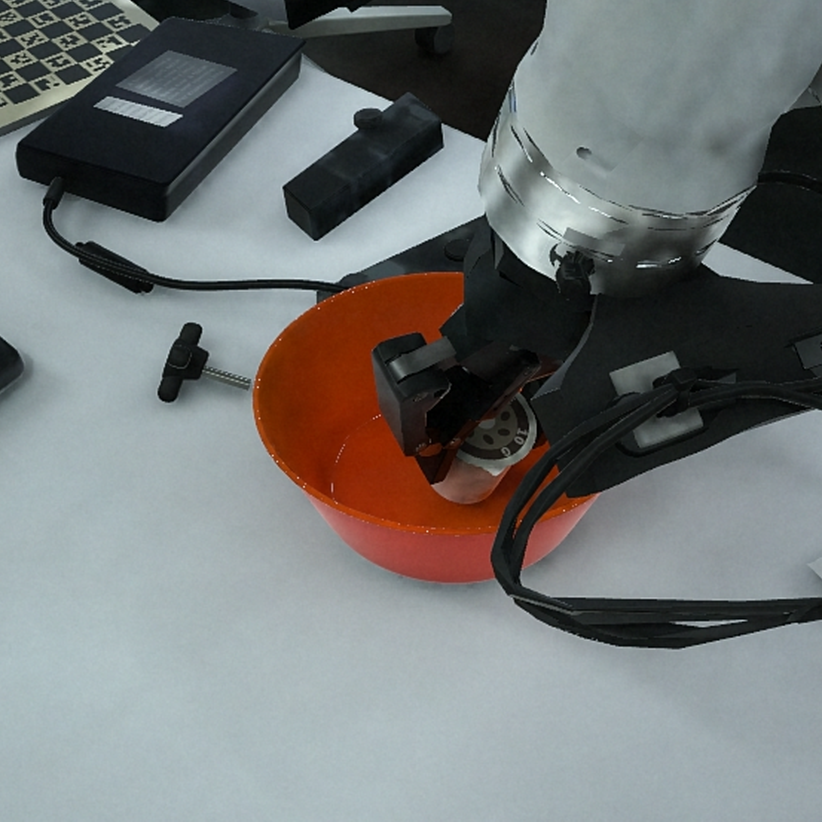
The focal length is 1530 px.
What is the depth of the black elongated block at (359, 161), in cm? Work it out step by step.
Physical size ≈ 4.2 cm
Opposite edges: (343, 139), (382, 193)
Size in pixels = √((382 - 343)² + (193 - 139)²) = 67 px
Distance = focal length × physical size / size in pixels = 1530 × 4.2 / 67 = 95.9 cm
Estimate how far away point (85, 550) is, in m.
0.714
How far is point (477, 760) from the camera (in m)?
0.610
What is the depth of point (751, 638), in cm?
65.1
